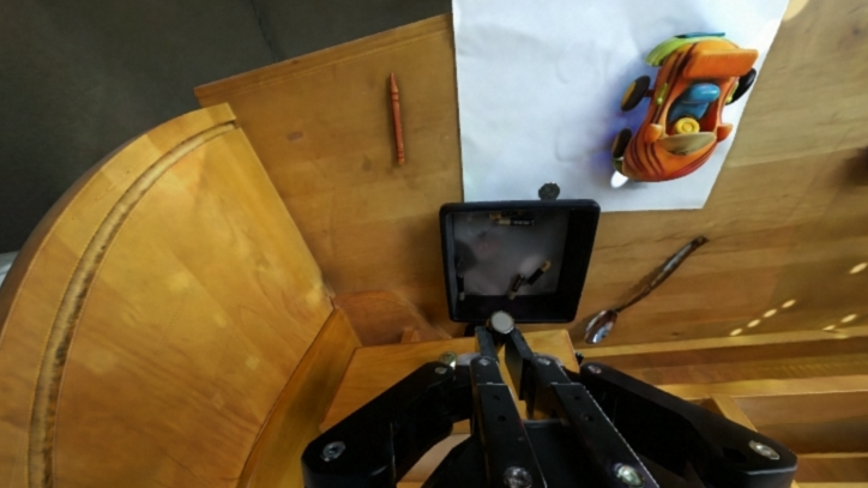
<question>need to line up on the black open box near (x=463, y=249), how much each way
Answer in centimetres.</question>
<answer>0.6 centimetres left; 2.2 centimetres up</answer>
<question>need to line up on the orange toy car, how much each way
Answer in centimetres.</question>
<answer>17.8 centimetres right; 15.0 centimetres up</answer>
<question>In the direction the gripper is pointing, how far off is the orange toy car? Answer in centimetres.</question>
<answer>12.6 centimetres</answer>
<question>With 10 centimetres more along my pointing direction, would I still be short of the metal spoon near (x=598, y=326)?</question>
<answer>Yes</answer>
<question>Tell me whether the jaws would still fall short of the black open box near (x=463, y=249) once pushed 9.8 centimetres along their axis.</question>
<answer>Yes</answer>
<question>Which side would I find the metal spoon on relative to my fingers, left or right?</question>
<answer>Right</answer>
